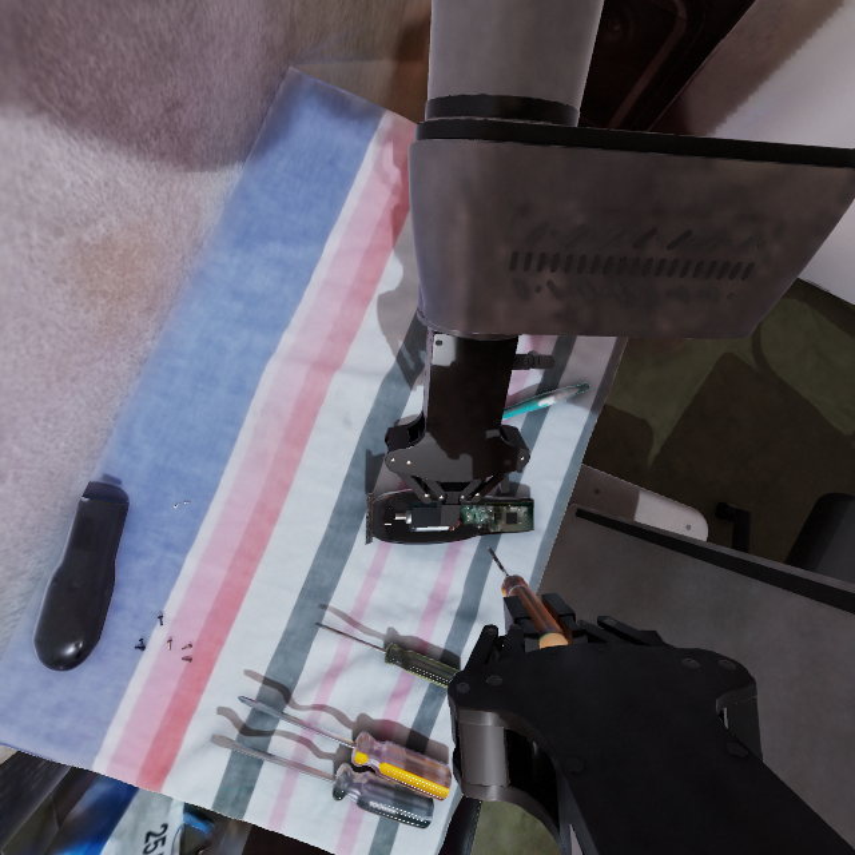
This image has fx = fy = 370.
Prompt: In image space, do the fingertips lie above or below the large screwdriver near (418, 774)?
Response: The fingertips appear above the large screwdriver near (418, 774) in the picture.

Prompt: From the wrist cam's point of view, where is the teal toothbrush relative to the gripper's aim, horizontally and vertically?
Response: Roughly 7.0cm right and 12.0cm up.

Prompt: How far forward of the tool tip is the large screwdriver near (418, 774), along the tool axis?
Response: That'd be 12.4cm.

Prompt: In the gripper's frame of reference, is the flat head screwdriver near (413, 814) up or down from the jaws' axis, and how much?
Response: Shift 21.0cm down.

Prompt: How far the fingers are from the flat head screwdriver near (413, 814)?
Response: That's about 24.9cm.

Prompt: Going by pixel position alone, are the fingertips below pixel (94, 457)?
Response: Yes.

